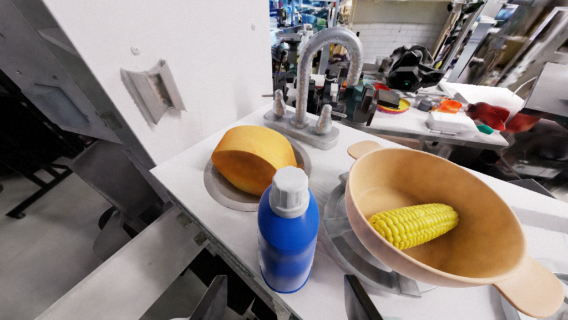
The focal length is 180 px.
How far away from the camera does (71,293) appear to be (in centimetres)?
24.5

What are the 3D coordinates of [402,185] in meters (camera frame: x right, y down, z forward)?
(0.133, 0.029, 0.203)

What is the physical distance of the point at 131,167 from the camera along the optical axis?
535mm

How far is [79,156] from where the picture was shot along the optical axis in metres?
0.443

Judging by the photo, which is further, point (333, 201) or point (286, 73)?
point (286, 73)

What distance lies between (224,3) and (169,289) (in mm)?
1177

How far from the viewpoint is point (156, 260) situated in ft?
1.132

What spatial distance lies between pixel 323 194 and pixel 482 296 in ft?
0.550

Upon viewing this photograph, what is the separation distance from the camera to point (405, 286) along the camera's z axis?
0.490ft

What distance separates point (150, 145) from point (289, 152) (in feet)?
0.673

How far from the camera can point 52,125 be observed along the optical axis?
75.3 cm

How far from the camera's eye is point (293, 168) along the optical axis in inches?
4.21

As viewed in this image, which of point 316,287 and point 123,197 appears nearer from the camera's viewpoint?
point 316,287

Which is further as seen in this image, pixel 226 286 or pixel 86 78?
pixel 86 78

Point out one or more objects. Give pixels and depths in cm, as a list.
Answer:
- tap knob (326, 124): 30.0 cm
- yellow corn cob (438, 223): 15.0 cm
- blue detergent bottle (276, 248): 10.8 cm
- light orange bowl (480, 250): 14.3 cm
- tap spout (319, 39): 24.7 cm

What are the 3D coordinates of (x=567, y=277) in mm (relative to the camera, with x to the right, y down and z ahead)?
(263, 109, 168)

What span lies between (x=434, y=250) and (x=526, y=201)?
20.0 cm

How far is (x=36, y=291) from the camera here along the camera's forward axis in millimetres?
890
